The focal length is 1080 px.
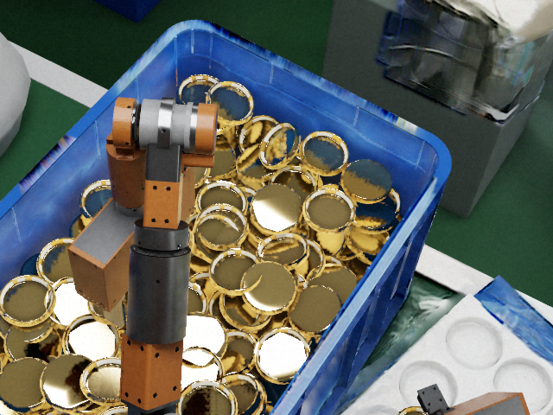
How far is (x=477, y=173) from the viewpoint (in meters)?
2.44

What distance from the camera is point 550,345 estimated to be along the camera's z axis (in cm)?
154.9

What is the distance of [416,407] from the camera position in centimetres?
142.5

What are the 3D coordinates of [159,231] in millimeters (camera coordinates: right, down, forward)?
(-106, 22, 985)

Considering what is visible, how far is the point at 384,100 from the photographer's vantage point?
243.7cm

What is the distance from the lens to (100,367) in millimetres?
1204

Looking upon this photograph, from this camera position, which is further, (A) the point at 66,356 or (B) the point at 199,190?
(B) the point at 199,190

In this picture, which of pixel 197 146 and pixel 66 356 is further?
pixel 66 356

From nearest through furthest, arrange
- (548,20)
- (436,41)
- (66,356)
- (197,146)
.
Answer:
(197,146)
(66,356)
(548,20)
(436,41)

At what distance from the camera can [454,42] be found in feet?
7.20

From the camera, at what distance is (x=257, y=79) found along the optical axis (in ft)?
4.75

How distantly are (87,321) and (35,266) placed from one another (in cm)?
11.6

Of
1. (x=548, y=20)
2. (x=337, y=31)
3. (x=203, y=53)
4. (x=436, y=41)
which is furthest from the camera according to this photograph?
(x=337, y=31)

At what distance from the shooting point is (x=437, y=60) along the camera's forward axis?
225.6cm

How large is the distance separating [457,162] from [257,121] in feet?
3.49

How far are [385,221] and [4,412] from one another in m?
0.52

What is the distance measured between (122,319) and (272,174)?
325 mm

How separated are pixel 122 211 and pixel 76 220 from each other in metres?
0.31

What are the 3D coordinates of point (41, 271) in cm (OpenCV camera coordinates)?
(-28.6, 7.7, 131.5)

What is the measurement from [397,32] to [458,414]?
46.01 inches

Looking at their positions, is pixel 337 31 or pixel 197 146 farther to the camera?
pixel 337 31

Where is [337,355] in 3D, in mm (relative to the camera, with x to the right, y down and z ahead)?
(77, 188, 1370)

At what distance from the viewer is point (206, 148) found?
0.97m
